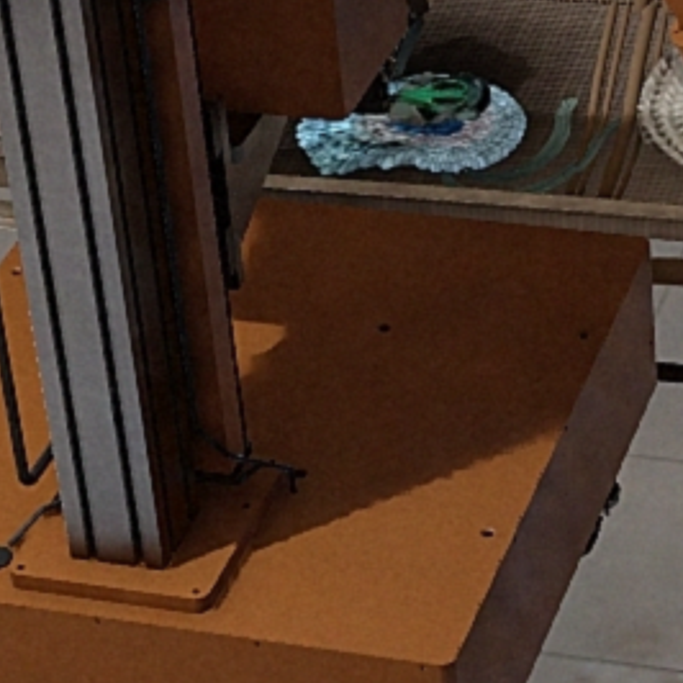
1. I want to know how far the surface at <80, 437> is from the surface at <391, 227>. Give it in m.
Roughly 0.56 meters.
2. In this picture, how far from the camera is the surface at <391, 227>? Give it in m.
Roughly 2.96 meters.
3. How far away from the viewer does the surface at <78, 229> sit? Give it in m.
Roughly 2.37 meters.
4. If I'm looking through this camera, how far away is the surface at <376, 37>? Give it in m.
Roughly 2.55 meters.
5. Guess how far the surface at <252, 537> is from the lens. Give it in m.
Roughly 2.59 meters.
